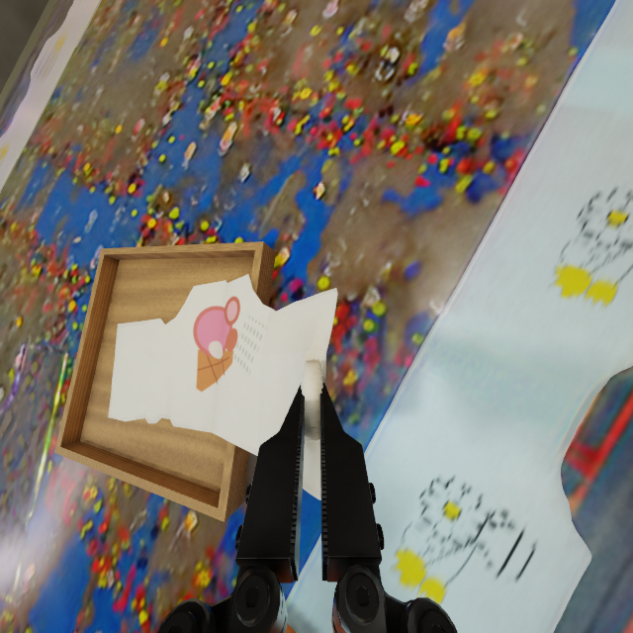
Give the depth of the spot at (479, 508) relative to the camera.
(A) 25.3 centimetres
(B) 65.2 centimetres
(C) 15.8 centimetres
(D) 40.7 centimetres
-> C
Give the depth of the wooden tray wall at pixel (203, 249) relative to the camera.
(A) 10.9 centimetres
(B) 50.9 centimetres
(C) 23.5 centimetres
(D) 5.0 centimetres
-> C
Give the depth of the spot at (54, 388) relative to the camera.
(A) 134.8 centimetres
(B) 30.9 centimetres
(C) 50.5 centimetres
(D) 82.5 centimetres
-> B
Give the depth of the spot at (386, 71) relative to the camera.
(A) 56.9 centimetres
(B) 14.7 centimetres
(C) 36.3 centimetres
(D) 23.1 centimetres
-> D
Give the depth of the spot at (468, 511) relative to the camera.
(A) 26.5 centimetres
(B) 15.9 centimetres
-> B
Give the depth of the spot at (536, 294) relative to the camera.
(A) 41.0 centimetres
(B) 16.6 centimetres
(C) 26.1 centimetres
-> B
